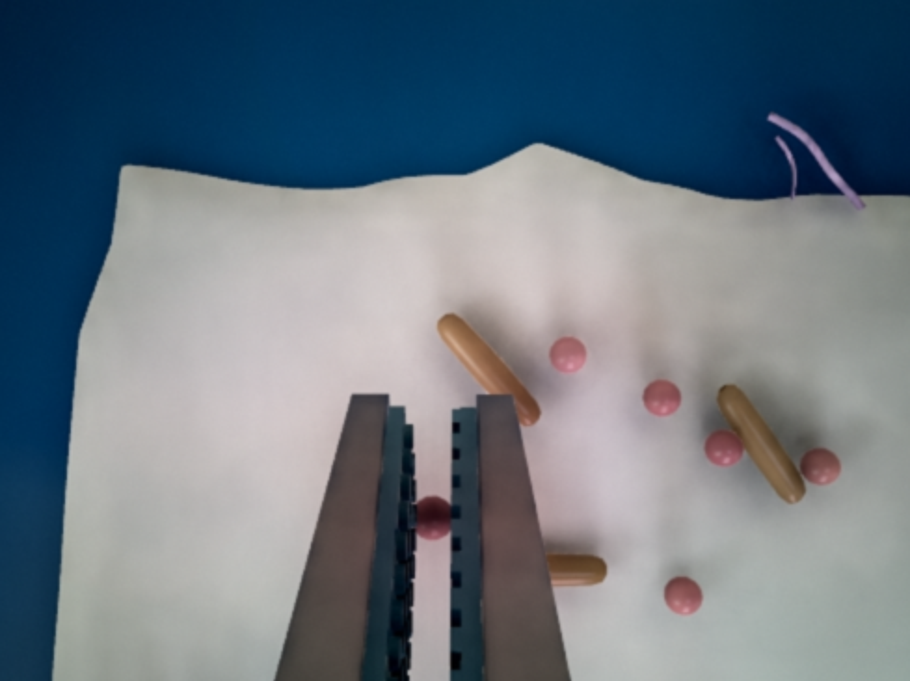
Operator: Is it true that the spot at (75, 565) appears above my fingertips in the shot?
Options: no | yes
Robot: no
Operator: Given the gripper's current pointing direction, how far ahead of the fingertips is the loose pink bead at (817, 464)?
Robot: 1.6 cm.
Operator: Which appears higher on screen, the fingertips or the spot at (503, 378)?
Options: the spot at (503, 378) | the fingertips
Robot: the spot at (503, 378)
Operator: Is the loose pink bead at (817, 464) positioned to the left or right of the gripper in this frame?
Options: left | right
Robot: right
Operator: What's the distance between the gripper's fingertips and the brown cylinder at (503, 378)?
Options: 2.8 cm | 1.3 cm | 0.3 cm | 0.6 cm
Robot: 2.8 cm
